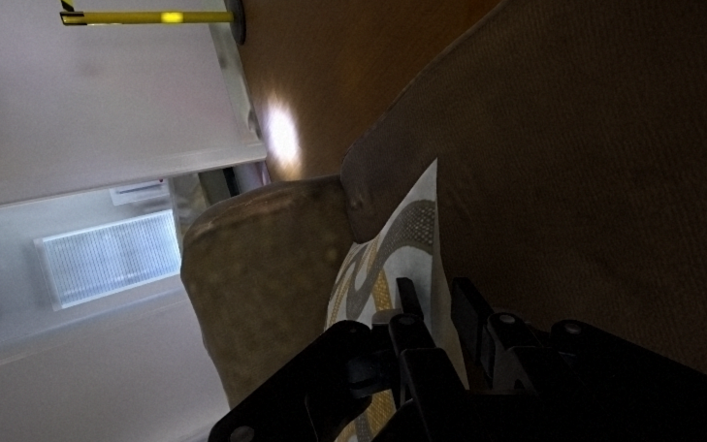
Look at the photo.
What's the depth to the point at 501,74?
1: 29.9cm
2: 12.6cm
3: 19.4cm
4: 8.2cm
Answer: 1
What's the z-distance of the point at 368,299 from the camera?
1: 20.9cm
2: 11.8cm
3: 37.1cm
4: 6.7cm
Answer: 1
How far away from the viewer does the point at 226,257 sit?
1: 27.9cm
2: 55.6cm
3: 110.5cm
Answer: 2
How far back from the lens is the point at 682,389?
1: 33.4cm
2: 8.9cm
3: 17.2cm
4: 64.6cm
Answer: 2
Depth comparison between the point at 334,252 and the point at 639,148: which is farther?
1: the point at 639,148
2: the point at 334,252
Answer: 2
Give me the range from the camera to the point at 566,46.
1: 25.3cm
2: 15.1cm
Answer: 1
